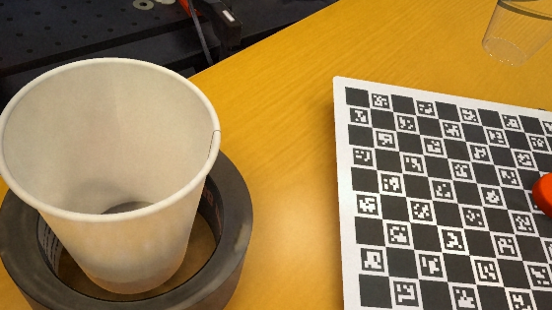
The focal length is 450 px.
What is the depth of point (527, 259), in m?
0.310
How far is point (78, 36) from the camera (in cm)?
43.5
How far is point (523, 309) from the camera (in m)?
0.287
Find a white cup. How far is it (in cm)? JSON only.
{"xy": [128, 119], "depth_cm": 23.9}
